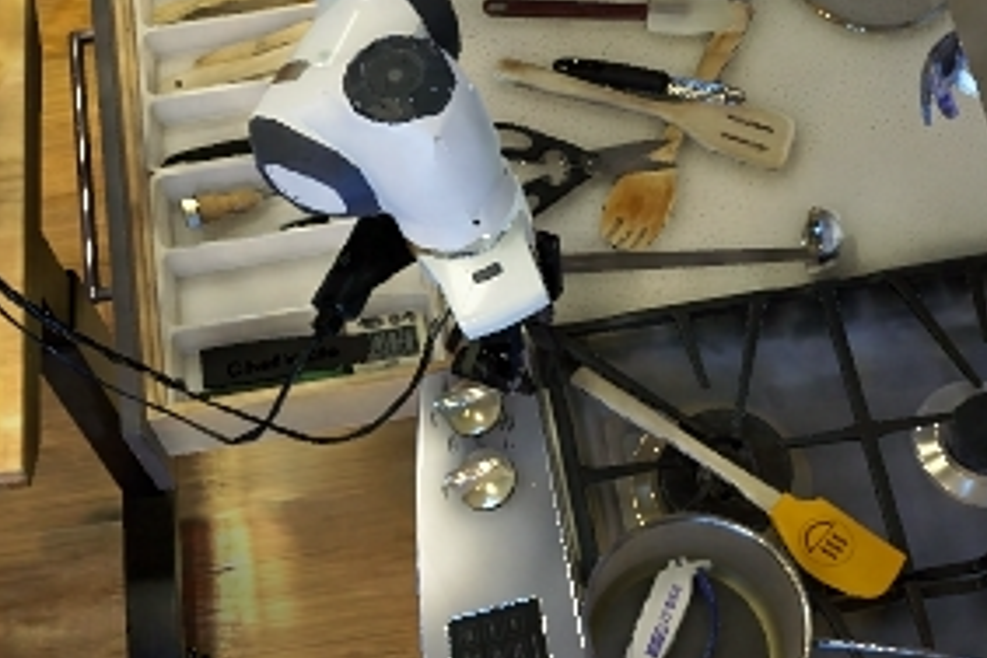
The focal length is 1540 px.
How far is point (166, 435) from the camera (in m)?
1.526
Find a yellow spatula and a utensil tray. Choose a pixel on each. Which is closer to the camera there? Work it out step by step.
Yellow spatula: pixel (824, 551), depth ≈ 125.6 cm
Utensil tray: pixel (159, 43), depth ≈ 173.5 cm
Compare the depths: 125.6 < 173.5
Closer to the camera: yellow spatula
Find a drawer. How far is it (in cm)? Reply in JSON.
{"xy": [110, 15], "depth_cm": 165.5}
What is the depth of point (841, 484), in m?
1.366
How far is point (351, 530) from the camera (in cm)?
230.6
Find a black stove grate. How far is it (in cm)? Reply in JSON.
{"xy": [596, 362], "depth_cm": 134.7}
